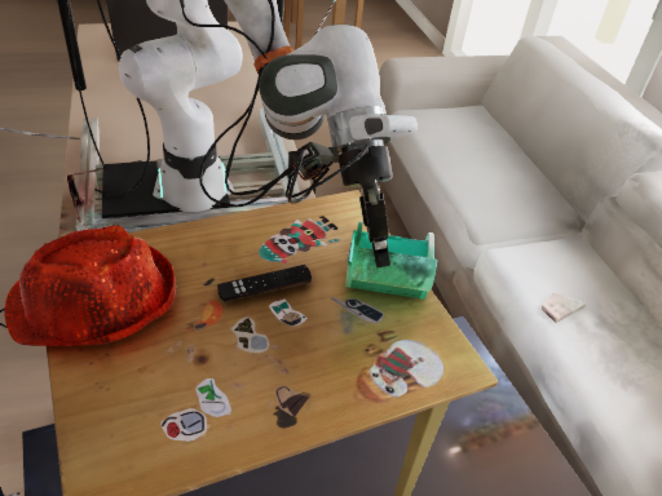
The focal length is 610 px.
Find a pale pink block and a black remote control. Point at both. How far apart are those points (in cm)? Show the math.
Pale pink block: pixel (566, 309), depth ≈ 174.5 cm
Black remote control: pixel (259, 283), depth ≈ 99.3 cm
Offset in the image plane ≈ 80.4 cm
Depth offset = 174.5 - 99.3 = 75.2 cm
Total distance = sqrt(offset in the image plane^2 + depth offset^2) = sqrt(80.4^2 + 75.2^2) = 110.1 cm
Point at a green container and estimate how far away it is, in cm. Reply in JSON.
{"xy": [414, 271], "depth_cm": 90.1}
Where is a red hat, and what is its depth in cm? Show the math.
Position in the image: (104, 296)
Opposite edges: (79, 231), (97, 344)
Size in the image = sqrt((97 - 79)^2 + (344 - 231)^2) = 114 px
True size ≈ 17.4 cm
Distance from the camera = focal length * true size / size in the image = 610 * 17.4 / 114 = 93.1 cm
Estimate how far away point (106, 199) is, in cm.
140.4
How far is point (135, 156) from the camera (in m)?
1.61
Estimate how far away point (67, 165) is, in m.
1.56
